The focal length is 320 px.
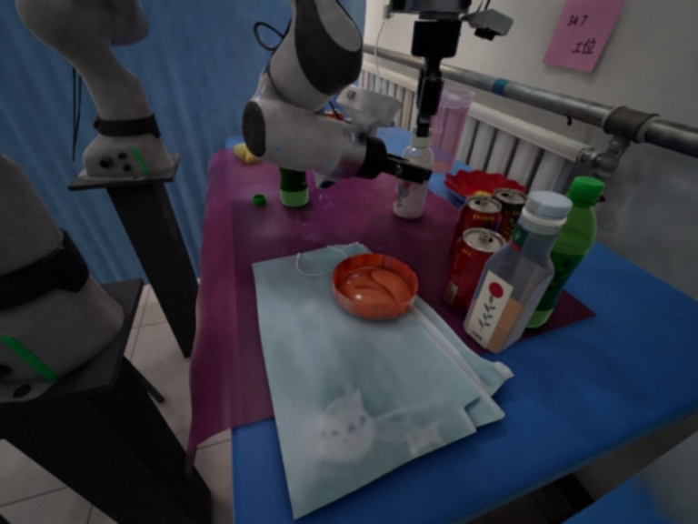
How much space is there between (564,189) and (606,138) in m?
0.124

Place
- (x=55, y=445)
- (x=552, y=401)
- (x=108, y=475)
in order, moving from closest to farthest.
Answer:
(x=552, y=401) → (x=55, y=445) → (x=108, y=475)

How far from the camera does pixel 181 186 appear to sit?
124.2cm

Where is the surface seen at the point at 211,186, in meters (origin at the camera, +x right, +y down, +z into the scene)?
(-0.362, -0.200, 0.836)

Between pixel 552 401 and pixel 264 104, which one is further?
pixel 264 104

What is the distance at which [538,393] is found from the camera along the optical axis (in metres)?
0.373

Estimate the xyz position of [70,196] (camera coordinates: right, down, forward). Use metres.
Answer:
(-1.006, -0.238, 1.147)

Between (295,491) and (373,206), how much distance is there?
578 millimetres

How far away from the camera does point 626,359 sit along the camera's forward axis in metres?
0.415

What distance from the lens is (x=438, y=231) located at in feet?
2.150

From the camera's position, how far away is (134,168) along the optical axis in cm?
80.6

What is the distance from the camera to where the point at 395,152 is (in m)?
1.056

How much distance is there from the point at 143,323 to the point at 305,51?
142.6cm

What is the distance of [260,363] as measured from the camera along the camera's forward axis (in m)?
0.392

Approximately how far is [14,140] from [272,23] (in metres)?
0.901

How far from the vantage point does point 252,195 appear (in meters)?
0.765

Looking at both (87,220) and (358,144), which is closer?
(358,144)

